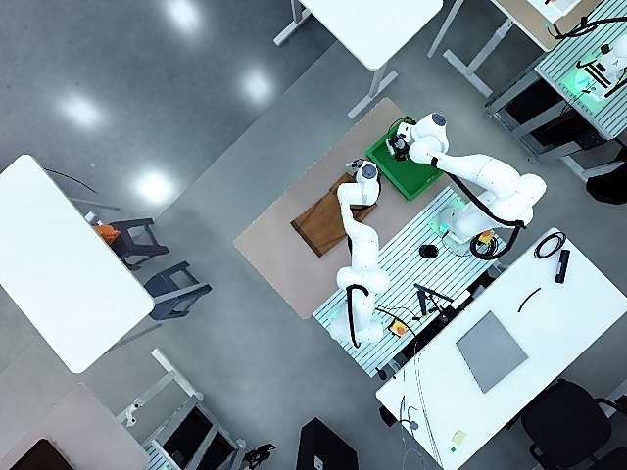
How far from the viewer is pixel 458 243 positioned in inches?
71.98

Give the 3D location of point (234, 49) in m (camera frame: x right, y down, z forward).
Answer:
(-0.688, -1.620, 2.709)

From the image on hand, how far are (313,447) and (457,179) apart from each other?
6.731 ft

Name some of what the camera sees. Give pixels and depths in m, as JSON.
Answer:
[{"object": "handheld enabling switch", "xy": [561, 275], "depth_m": 1.709}]

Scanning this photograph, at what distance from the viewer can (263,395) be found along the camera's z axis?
8.563 feet

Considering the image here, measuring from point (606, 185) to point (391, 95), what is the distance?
1747mm

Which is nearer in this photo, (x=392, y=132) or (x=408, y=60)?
(x=392, y=132)

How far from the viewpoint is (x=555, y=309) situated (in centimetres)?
174.2

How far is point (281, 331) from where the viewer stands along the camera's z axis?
261.9 centimetres

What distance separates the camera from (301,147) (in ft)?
8.724

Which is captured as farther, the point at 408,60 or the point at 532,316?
the point at 408,60

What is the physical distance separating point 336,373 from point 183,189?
6.683ft

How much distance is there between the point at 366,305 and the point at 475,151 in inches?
78.75

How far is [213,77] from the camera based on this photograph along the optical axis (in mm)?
2710

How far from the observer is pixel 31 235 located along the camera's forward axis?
180.5 centimetres

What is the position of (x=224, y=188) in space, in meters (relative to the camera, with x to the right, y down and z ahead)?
(-0.764, -0.401, 2.676)

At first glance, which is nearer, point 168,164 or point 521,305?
point 521,305

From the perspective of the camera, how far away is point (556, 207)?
255.6cm
